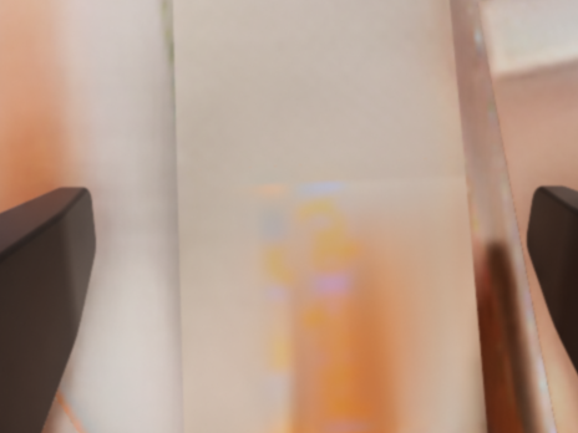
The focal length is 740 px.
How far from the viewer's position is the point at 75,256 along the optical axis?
0.098 meters

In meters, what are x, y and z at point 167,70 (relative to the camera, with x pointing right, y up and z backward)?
(-0.020, 0.024, -0.122)

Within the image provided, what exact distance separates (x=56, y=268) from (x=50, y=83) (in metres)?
0.042

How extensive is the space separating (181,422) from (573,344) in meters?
0.060

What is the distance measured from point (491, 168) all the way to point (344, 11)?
36 mm

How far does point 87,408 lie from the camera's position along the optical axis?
0.118 meters

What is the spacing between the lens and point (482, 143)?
0.123 metres

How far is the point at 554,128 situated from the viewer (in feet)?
0.399

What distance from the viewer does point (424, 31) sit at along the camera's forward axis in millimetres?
119

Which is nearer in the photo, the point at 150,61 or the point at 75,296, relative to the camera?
the point at 75,296

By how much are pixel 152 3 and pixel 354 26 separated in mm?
34

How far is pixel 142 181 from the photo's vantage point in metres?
0.121

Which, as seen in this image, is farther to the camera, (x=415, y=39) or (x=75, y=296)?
(x=415, y=39)

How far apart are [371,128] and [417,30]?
0.73 inches

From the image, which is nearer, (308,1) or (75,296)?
(75,296)

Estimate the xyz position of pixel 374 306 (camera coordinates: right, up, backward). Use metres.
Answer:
(0.013, -0.014, -0.115)

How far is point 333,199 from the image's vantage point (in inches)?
4.57

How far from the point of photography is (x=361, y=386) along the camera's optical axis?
0.114 m

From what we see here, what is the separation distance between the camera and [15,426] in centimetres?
8.3

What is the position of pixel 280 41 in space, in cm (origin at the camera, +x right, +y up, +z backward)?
(-0.1, 2.8, -11.8)

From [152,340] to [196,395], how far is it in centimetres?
1.2
